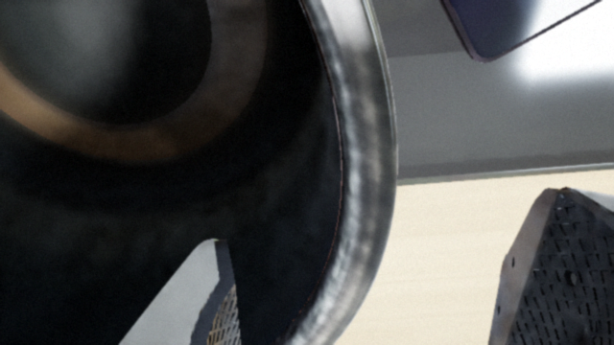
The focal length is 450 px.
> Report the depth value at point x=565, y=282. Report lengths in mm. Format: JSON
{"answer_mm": 68}
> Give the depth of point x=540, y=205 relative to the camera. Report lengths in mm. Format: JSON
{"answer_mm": 75}
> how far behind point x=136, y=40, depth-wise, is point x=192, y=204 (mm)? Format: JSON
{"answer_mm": 44}
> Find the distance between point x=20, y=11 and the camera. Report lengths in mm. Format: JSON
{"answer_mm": 206}
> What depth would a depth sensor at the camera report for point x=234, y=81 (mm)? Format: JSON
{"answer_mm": 228}
